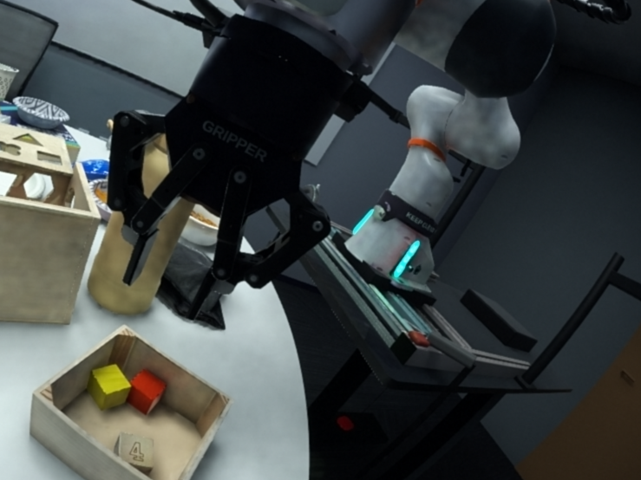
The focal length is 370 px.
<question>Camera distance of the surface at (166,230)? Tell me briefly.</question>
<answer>383 millimetres, roughly.</answer>
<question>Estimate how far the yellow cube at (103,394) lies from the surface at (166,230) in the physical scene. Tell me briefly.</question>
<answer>191 millimetres or so.</answer>
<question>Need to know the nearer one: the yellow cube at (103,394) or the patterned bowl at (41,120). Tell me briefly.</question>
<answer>The yellow cube is closest.</answer>
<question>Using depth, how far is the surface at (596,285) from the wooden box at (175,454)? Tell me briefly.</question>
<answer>Approximately 934 millimetres.</answer>
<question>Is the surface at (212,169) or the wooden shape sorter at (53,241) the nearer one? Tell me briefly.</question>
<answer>The surface at (212,169) is nearer the lens.</answer>
